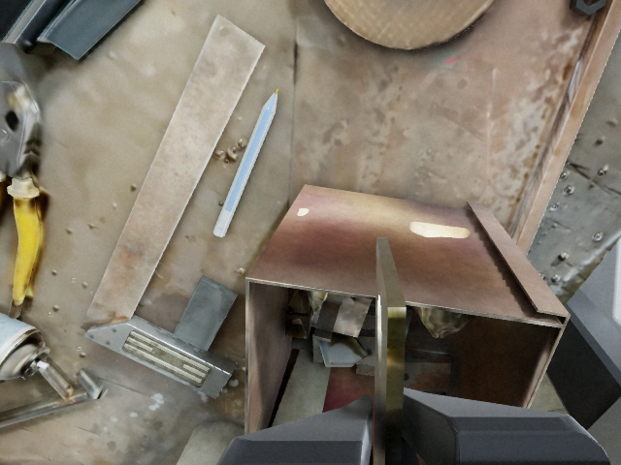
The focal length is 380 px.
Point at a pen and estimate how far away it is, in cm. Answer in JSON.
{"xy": [249, 158], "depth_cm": 30.6}
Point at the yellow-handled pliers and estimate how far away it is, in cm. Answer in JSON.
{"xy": [4, 114], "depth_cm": 29.9}
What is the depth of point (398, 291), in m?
0.07
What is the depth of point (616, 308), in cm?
87.7
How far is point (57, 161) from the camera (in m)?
0.33
